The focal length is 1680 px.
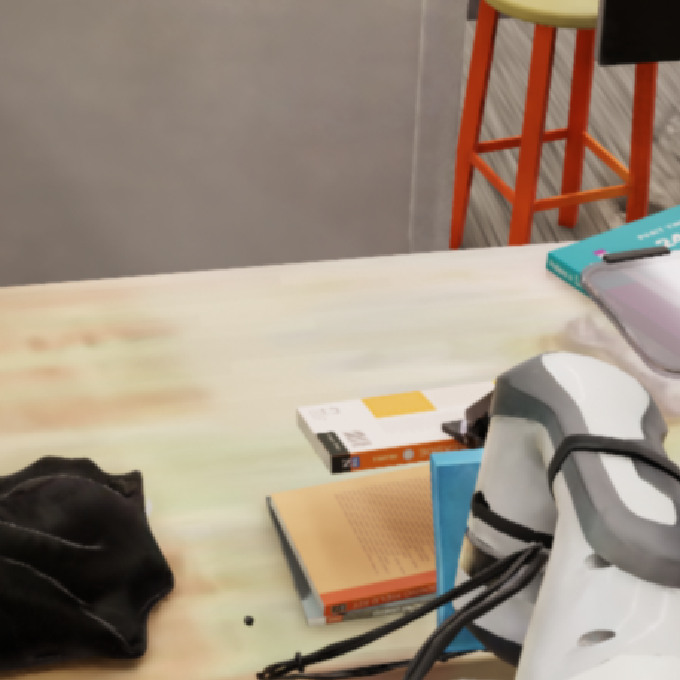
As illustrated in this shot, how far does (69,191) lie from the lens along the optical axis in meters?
2.516

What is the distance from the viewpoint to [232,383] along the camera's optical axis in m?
1.540

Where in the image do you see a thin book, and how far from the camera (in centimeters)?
(313, 606), 128.1 centimeters

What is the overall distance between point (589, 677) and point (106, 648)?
0.588 meters

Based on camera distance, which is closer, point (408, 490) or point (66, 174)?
point (408, 490)

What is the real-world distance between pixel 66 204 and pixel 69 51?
24.8 centimetres

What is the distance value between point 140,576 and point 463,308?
493 millimetres

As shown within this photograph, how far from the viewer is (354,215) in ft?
8.391

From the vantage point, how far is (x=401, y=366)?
5.150 ft

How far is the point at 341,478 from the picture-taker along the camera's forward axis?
1.427 meters

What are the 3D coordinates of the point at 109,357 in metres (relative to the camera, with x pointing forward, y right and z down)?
(1.569, -0.216, 0.017)

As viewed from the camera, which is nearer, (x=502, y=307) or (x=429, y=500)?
(x=429, y=500)

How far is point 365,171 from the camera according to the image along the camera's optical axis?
8.260 feet

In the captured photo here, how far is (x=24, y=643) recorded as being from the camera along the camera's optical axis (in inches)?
48.58

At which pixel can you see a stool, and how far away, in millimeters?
(563, 14), 3109 millimeters

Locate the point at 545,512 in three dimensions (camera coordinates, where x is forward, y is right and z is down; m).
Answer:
(0.934, 0.114, 0.096)

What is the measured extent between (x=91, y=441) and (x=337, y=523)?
251 millimetres

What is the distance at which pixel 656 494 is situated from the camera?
824 mm

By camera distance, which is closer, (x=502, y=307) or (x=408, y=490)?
(x=408, y=490)
